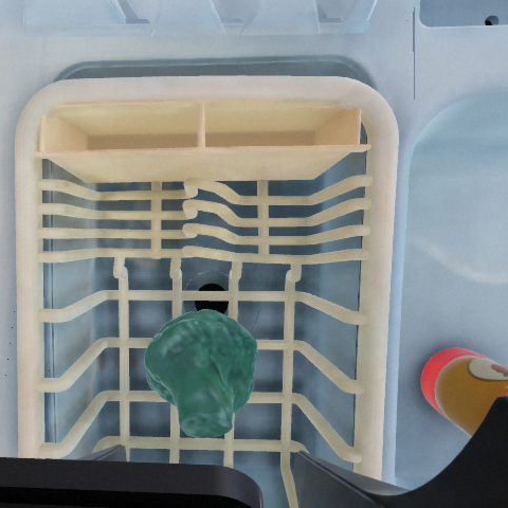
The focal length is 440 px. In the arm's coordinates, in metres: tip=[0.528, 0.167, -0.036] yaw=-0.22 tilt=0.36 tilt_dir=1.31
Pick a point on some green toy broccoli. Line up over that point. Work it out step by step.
Green toy broccoli: at (212, 370)
Where the gripper would land: (209, 415)
Error right in the picture ≈ 0.001 m
Error up in the picture ≈ 0.026 m
Picture right, in the arm's axes = (cos(yaw), sin(yaw)) = (cos(-0.22), sin(-0.22)) = (0.976, -0.218)
Picture up, in the arm's axes = (-sin(yaw), cos(yaw)) = (0.218, 0.976)
Move = error right · picture right + error up · picture up = 0.001 · (0.976, -0.218) + 0.026 · (0.218, 0.976) = (0.007, 0.025) m
Goal = tip + move = (0.528, 0.167) + (0.007, 0.025) = (0.535, 0.192) m
Length of the move = √(0.007² + 0.025²) = 0.026 m
Lined up already (within 0.02 m)? 0.026 ≥ 0.02, so no
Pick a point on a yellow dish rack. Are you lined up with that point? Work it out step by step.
Yellow dish rack: at (327, 116)
Where the gripper would land: (209, 415)
Error right in the picture ≈ 0.045 m
Error up in the picture ≈ 0.123 m
Picture right, in the arm's axes = (cos(yaw), sin(yaw)) = (cos(-0.22), sin(-0.22)) = (0.976, -0.218)
Picture up, in the arm's axes = (-sin(yaw), cos(yaw)) = (0.218, 0.976)
Move = error right · picture right + error up · picture up = 0.045 · (0.976, -0.218) + 0.123 · (0.218, 0.976) = (0.071, 0.110) m
Goal = tip + move = (0.528, 0.167) + (0.071, 0.110) = (0.599, 0.277) m
Length of the move = √(0.071² + 0.110²) = 0.131 m
Lined up (within 0.02 m)? 0.131 ≥ 0.02, so no
